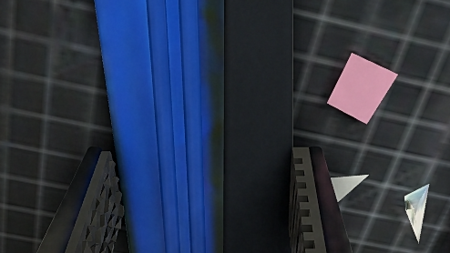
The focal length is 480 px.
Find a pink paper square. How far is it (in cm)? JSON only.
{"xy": [362, 75], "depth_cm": 11.3}
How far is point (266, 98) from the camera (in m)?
0.11
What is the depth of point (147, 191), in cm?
12.3
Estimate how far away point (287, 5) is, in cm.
10.2
